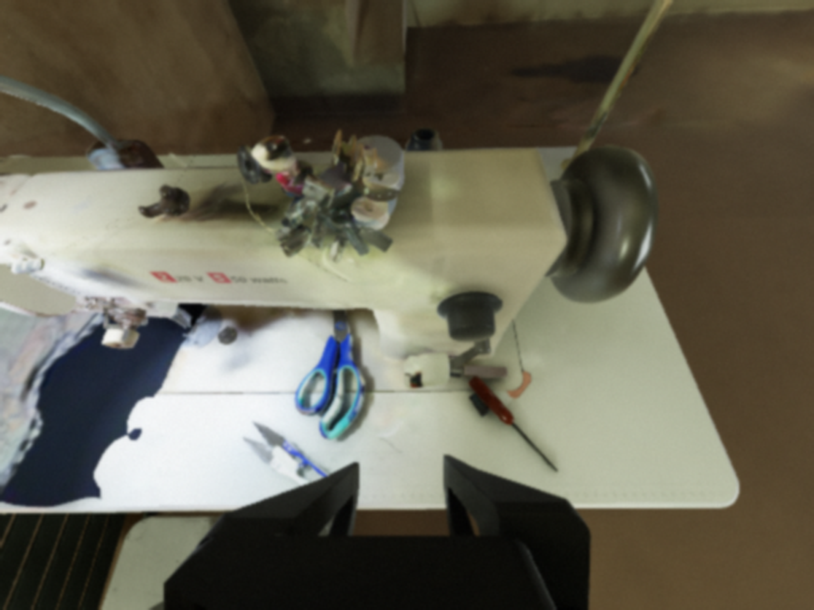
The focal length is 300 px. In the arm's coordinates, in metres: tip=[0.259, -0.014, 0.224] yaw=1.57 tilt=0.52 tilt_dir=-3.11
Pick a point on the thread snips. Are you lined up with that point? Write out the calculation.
Thread snips: pixel (277, 448)
Spot straight below the gripper: (407, 464)
Error right in the image ≈ -0.142 m
Error up in the image ≈ 0.014 m
Image right, in the arm's axes = (cos(yaw), sin(yaw)) = (cos(1.57), sin(1.57)) = (0.001, 1.000)
Image up, in the arm's axes = (-sin(yaw), cos(yaw)) = (-1.000, 0.001)
Move = error right * image right + error up * image up = -0.142 * (0.001, 1.000) + 0.014 * (-1.000, 0.001) = (-0.014, -0.142) m
Target = tip + move = (0.259, -0.014) + (-0.014, -0.142) = (0.245, -0.156) m
Length of the move = sqrt((-0.014)^2 + (-0.142)^2) = 0.143 m
Lined up (within 0.02 m)? 0.143 >= 0.02, so no
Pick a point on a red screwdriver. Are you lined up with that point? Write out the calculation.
Red screwdriver: pixel (506, 420)
Spot straight below the gripper: (407, 464)
Error right in the image ≈ 0.109 m
Error up in the image ≈ 0.042 m
Image right, in the arm's axes = (cos(yaw), sin(yaw)) = (cos(1.57), sin(1.57)) = (0.001, 1.000)
Image up, in the arm's axes = (-sin(yaw), cos(yaw)) = (-1.000, 0.001)
Move = error right * image right + error up * image up = 0.109 * (0.001, 1.000) + 0.042 * (-1.000, 0.001) = (-0.042, 0.109) m
Target = tip + move = (0.259, -0.014) + (-0.042, 0.109) = (0.217, 0.095) m
Length of the move = sqrt((-0.042)^2 + 0.109^2) = 0.117 m
Lined up (within 0.02 m)? 0.117 >= 0.02, so no
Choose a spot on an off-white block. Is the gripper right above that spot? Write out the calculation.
Off-white block: pixel (420, 369)
Spot straight below the gripper: (407, 464)
Error right in the image ≈ 0.014 m
Error up in the image ≈ 0.083 m
Image right, in the arm's axes = (cos(yaw), sin(yaw)) = (cos(1.57), sin(1.57)) = (0.001, 1.000)
Image up, in the arm's axes = (-sin(yaw), cos(yaw)) = (-1.000, 0.001)
Move = error right * image right + error up * image up = 0.014 * (0.001, 1.000) + 0.083 * (-1.000, 0.001) = (-0.083, 0.014) m
Target = tip + move = (0.259, -0.014) + (-0.083, 0.014) = (0.176, 0.000) m
Length of the move = sqrt((-0.083)^2 + 0.014^2) = 0.084 m
Lined up (within 0.02 m)? 0.084 >= 0.02, so no
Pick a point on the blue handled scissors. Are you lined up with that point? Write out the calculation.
Blue handled scissors: pixel (339, 324)
Spot straight below the gripper: (407, 464)
Error right in the image ≈ -0.087 m
Error up in the image ≈ 0.159 m
Image right, in the arm's axes = (cos(yaw), sin(yaw)) = (cos(1.57), sin(1.57)) = (0.001, 1.000)
Image up, in the arm's axes = (-sin(yaw), cos(yaw)) = (-1.000, 0.001)
Move = error right * image right + error up * image up = -0.087 * (0.001, 1.000) + 0.159 * (-1.000, 0.001) = (-0.159, -0.087) m
Target = tip + move = (0.259, -0.014) + (-0.159, -0.087) = (0.100, -0.101) m
Length of the move = sqrt((-0.159)^2 + (-0.087)^2) = 0.181 m
Lined up (within 0.02 m)? 0.181 >= 0.02, so no
